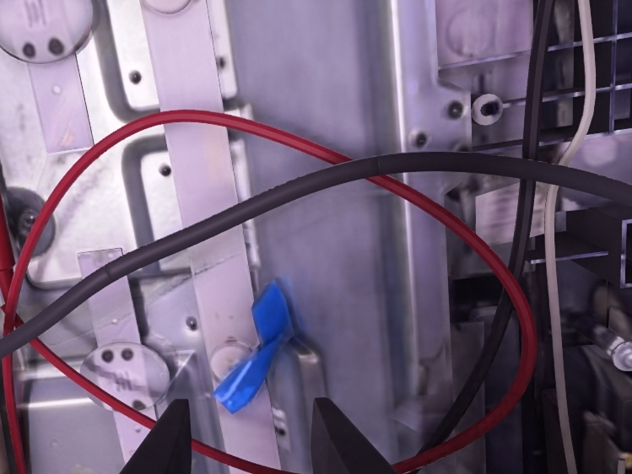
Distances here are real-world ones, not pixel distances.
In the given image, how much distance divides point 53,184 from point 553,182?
0.128 meters

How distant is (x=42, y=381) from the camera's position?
16.8cm

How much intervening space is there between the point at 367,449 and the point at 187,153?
0.096 meters

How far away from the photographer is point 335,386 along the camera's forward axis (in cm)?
15.8

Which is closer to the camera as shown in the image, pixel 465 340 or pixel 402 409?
pixel 402 409

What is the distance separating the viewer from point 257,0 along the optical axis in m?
0.134

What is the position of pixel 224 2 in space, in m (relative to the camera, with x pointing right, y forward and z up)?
(-0.025, 0.139, 0.062)

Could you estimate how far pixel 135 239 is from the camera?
0.154 m

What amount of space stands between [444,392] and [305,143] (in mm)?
73

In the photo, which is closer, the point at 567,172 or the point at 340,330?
the point at 567,172

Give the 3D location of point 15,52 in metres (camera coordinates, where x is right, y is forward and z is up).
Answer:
(-0.082, 0.133, 0.050)

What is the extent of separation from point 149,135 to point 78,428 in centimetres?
10.4

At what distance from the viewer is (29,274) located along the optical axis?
0.504 ft

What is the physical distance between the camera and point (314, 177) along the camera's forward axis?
0.106 meters

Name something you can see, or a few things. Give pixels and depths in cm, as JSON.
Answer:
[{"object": "red test probe cable", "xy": [528, 342], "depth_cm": 13.0}, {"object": "blue tape scrap", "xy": [279, 325], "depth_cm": 15.4}]

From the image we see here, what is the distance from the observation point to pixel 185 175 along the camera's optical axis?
0.487 feet

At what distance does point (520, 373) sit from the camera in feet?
0.436

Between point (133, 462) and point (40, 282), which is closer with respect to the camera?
point (133, 462)
